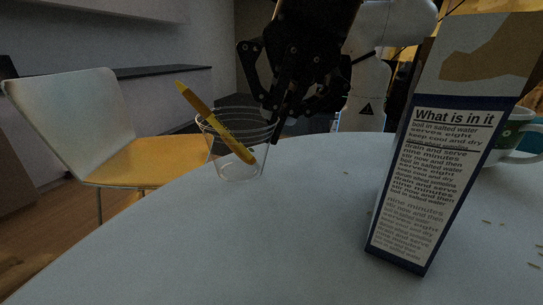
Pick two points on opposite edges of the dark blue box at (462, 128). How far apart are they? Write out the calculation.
True span ≈ 15.8 cm
Edges: (418, 275), (497, 12)
Span in pixels = √((497 - 418)² + (275 - 12)²) = 275 px
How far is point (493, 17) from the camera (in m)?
0.087
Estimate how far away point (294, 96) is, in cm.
22.4
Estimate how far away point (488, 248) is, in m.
0.178
